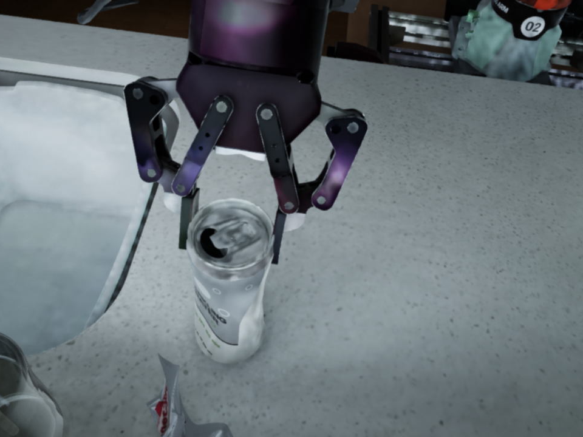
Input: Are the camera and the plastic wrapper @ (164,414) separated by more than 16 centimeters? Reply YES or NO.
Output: YES
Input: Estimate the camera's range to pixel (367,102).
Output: Around 68.8 centimeters
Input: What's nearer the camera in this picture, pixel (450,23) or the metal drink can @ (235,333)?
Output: The metal drink can @ (235,333)
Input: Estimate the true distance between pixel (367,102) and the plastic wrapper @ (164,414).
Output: Around 47.9 centimeters
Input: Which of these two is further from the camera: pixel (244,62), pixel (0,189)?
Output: Pixel (0,189)
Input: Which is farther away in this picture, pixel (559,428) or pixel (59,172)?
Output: Pixel (59,172)
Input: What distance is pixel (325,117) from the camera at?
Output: Around 29.8 centimeters
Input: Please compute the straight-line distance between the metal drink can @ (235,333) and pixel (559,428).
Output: Around 28.6 centimeters
